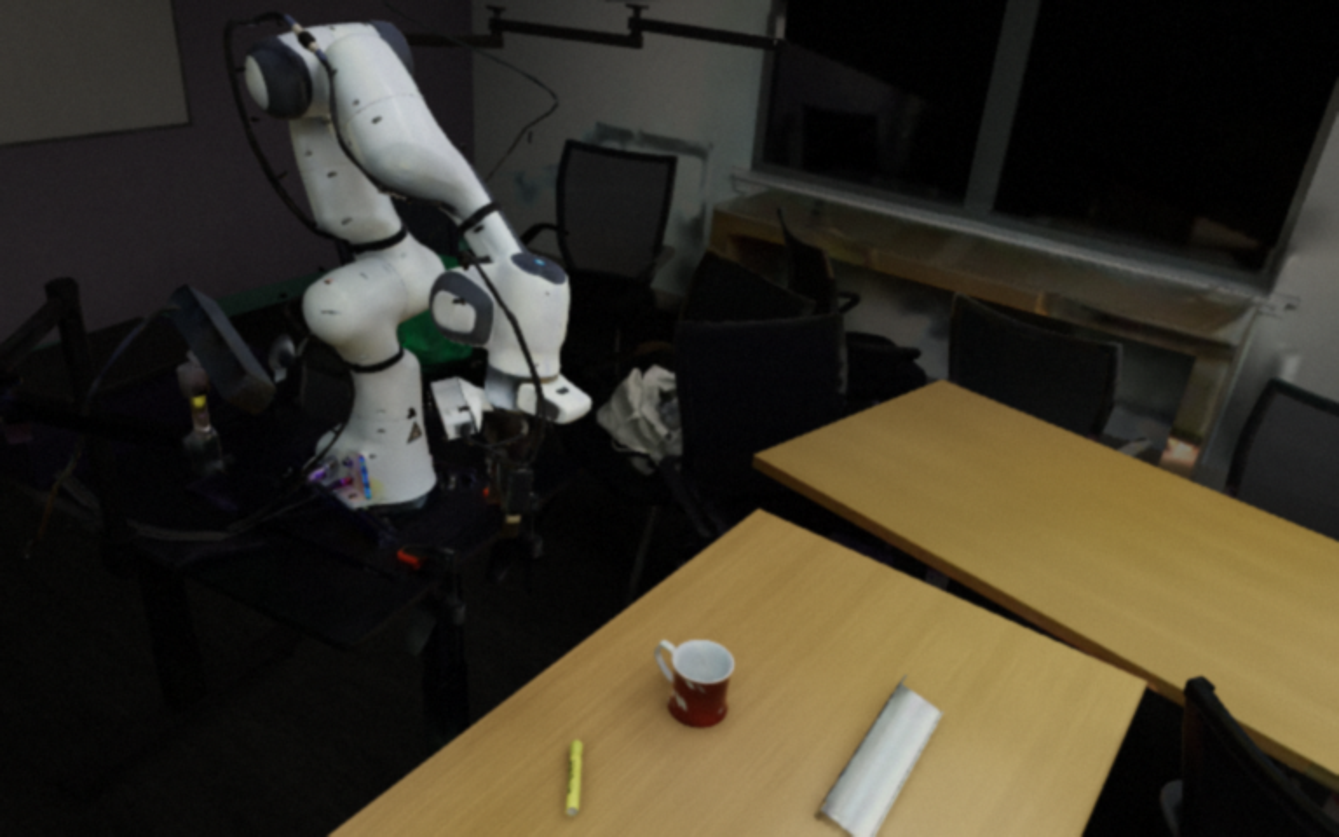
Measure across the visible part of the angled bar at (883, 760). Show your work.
Actual size ~ 8.8 cm
Endpoints: (857, 744), (908, 776)
Size in the image = sqrt((908 - 857)**2 + (776 - 744)**2) = 60 px
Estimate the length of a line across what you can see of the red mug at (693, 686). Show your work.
Actual size ~ 12.5 cm
Endpoints: (693, 640), (693, 727)
Size in the image = 727 - 640 = 87 px
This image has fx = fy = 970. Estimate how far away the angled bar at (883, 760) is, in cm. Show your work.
Distance from the camera = focal length * actual size / size in the image = 970 * 8.8 / 60 = 142.3 cm
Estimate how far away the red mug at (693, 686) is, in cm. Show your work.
Distance from the camera = focal length * actual size / size in the image = 970 * 12.5 / 87 = 139.4 cm
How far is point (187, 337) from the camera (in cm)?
85.2
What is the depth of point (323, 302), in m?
1.352
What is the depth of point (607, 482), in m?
2.561
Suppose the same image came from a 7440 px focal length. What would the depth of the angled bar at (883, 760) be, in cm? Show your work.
Distance from the camera = focal length * actual size / size in the image = 7440 * 8.8 / 60 = 1091.2 cm
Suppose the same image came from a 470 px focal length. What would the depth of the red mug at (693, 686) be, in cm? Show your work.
Distance from the camera = focal length * actual size / size in the image = 470 * 12.5 / 87 = 67.5 cm
